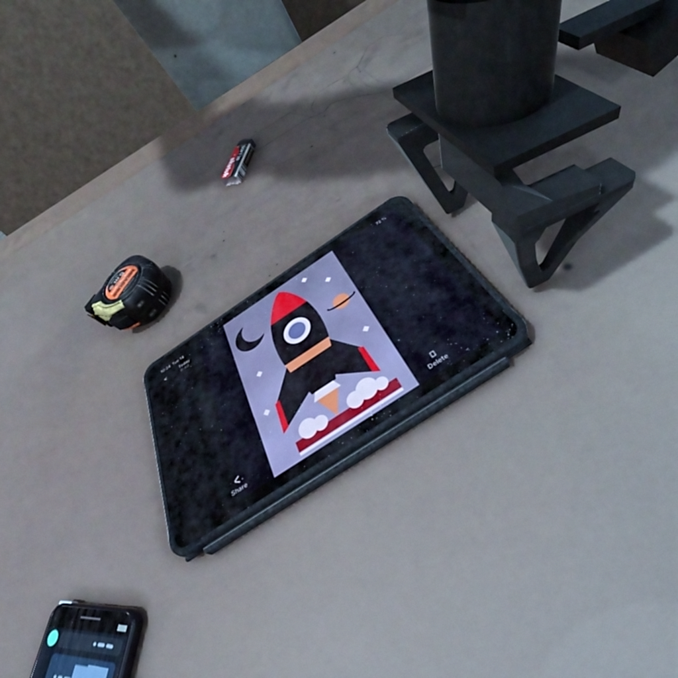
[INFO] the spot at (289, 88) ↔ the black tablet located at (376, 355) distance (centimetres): 41
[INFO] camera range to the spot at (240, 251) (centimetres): 45
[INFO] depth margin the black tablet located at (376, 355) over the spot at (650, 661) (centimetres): 12
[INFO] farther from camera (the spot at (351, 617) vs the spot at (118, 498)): spot at (118, 498)
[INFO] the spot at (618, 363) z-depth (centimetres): 26
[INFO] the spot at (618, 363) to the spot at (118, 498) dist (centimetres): 35
